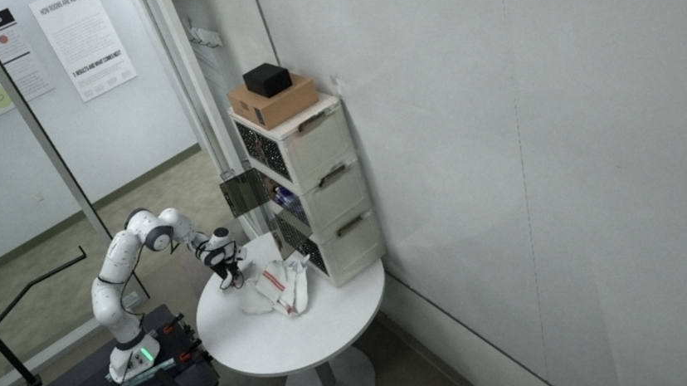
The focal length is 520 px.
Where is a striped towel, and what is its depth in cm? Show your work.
Position in the image: (294, 293)
Edge pixels: (286, 314), (301, 272)
Size in pixels = √((301 - 286)² + (314 - 272)²) = 45 px
Physical size ≈ 20.0 cm
Depth = focal length · physical size / size in pixels = 520 · 20.0 / 45 = 231.1 cm
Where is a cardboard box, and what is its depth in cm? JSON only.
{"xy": [265, 115], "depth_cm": 197.6}
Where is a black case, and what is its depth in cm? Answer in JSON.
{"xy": [273, 82], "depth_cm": 199.2}
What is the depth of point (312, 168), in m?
2.064
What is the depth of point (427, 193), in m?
1.874
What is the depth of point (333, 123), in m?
2.050
